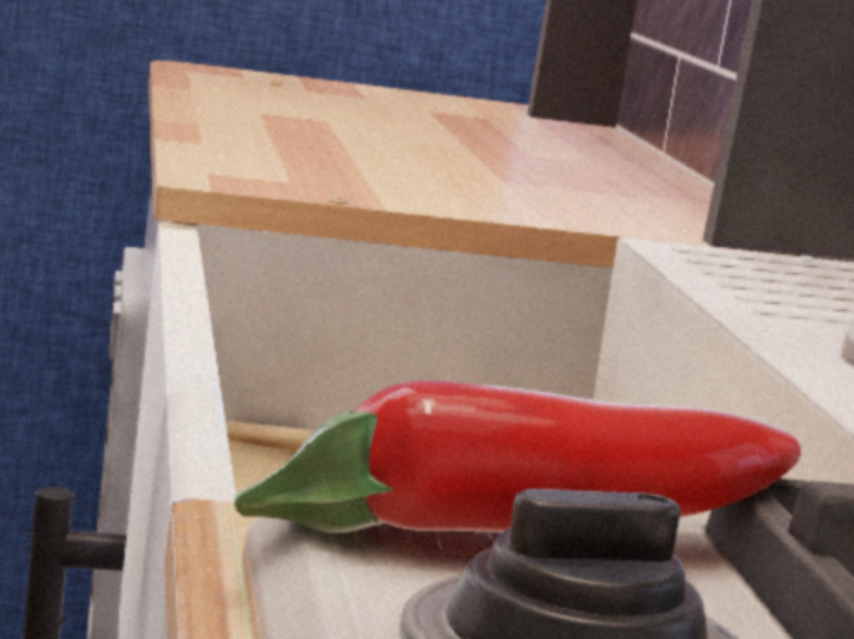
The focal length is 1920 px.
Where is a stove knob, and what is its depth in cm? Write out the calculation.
Position in the image: (558, 616)
Endpoints: (458, 582), (697, 592)
Size in the image = √((697 - 458)² + (592 - 582)²) = 239 px
Actual size ≈ 3.3 cm
Depth = focal length × actual size / size in the image = 1920 × 3.3 / 239 = 26.5 cm
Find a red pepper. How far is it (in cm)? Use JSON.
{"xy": [431, 471], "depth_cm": 28.6}
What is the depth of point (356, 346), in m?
0.672
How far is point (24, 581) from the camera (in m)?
1.118
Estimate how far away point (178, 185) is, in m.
0.650
